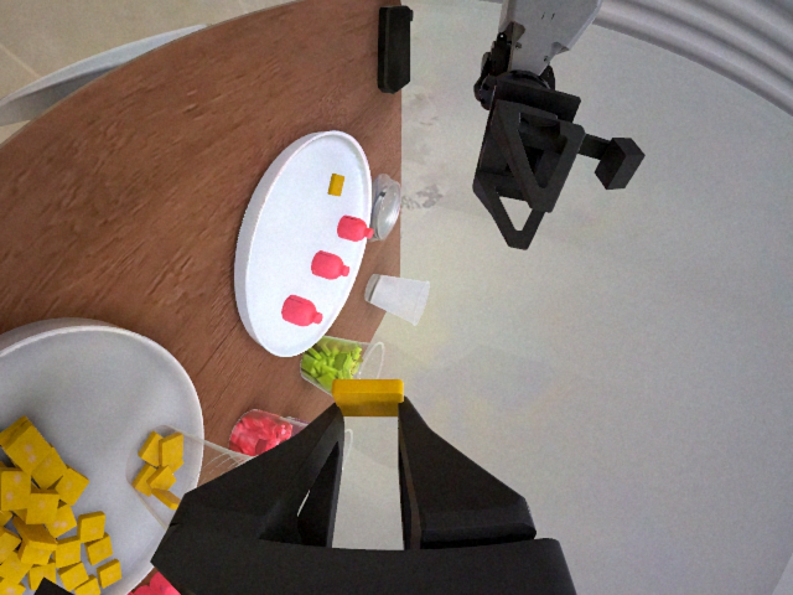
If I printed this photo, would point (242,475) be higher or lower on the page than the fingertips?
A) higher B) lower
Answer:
B
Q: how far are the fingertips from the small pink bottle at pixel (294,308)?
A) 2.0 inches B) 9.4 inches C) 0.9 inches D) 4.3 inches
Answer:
B
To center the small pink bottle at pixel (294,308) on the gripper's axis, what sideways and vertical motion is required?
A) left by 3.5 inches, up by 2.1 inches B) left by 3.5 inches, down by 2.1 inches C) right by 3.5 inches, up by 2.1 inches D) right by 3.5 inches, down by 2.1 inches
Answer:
B
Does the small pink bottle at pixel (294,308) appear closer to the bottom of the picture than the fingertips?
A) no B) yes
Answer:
A
